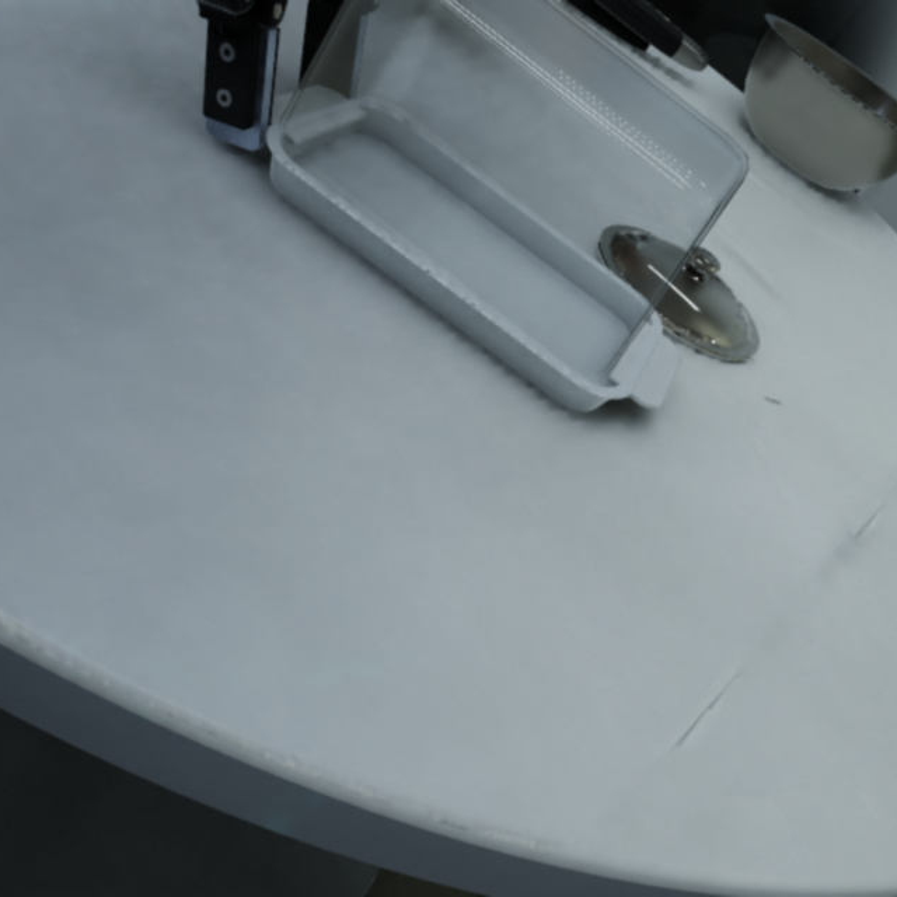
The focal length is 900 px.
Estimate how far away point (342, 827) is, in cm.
19.1
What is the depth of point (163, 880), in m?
0.85
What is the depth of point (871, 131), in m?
0.70
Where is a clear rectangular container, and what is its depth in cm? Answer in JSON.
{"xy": [587, 222], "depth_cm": 28.8}
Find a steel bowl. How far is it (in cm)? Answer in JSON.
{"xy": [830, 100], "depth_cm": 69.4}
